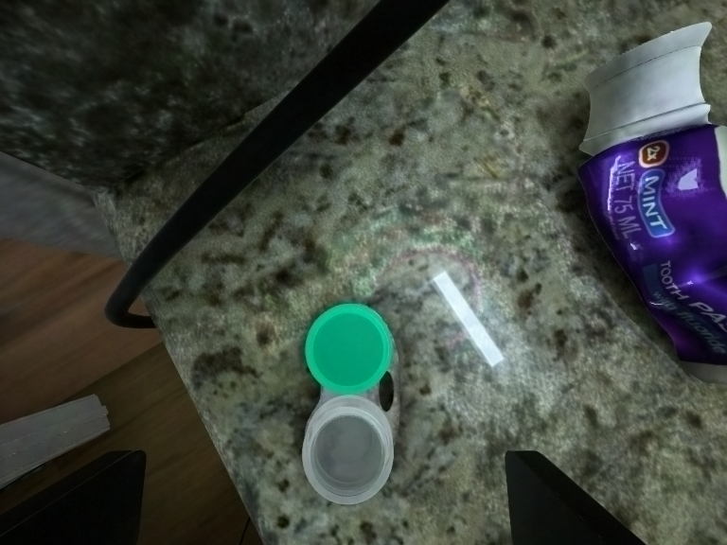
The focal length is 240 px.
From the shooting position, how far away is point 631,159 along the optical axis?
9.0 centimetres

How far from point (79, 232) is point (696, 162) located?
284mm

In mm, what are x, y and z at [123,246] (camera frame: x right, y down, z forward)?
(-107, -12, 107)

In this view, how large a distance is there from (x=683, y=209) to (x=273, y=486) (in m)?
0.186

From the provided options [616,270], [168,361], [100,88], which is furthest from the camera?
[168,361]

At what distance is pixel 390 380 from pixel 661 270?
11.1cm

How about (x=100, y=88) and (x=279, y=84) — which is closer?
(x=100, y=88)

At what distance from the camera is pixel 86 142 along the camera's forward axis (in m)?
0.090

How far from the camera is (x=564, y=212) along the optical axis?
0.351ft

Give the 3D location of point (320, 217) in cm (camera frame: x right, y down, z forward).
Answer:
(-1.9, -2.5, 10.7)

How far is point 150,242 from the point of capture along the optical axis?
0.210 feet

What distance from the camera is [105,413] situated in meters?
0.881

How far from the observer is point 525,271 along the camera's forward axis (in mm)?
104

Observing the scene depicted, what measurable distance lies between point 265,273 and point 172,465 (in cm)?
121.8

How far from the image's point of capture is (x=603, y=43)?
0.119 metres

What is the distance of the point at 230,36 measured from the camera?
0.087 m

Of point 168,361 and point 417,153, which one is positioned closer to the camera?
point 417,153
